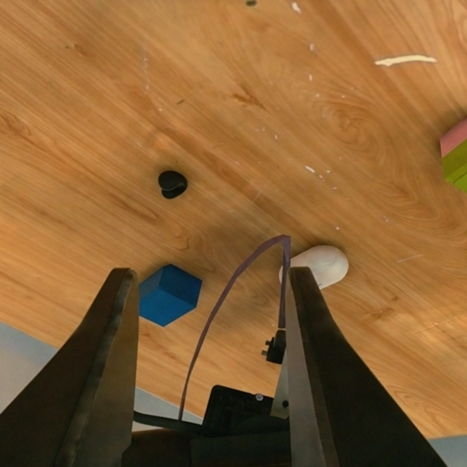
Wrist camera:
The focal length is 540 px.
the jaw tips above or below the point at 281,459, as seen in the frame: above
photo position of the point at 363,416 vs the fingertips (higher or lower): lower
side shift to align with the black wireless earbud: left 1.7 in
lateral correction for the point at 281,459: right
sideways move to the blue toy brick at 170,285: left 2.1 in
